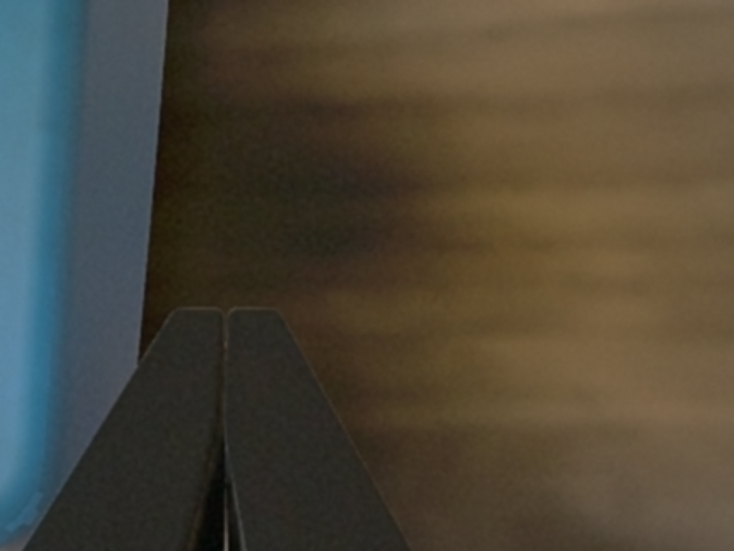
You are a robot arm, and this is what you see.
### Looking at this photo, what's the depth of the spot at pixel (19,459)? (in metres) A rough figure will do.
about 0.09 metres

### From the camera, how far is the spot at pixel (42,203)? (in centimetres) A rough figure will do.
about 9 centimetres

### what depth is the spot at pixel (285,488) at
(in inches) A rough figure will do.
about 3 inches

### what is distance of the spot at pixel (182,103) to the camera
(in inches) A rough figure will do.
about 5 inches

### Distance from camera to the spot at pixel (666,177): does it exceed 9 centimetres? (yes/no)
yes

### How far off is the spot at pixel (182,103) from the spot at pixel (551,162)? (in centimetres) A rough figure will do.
about 4 centimetres

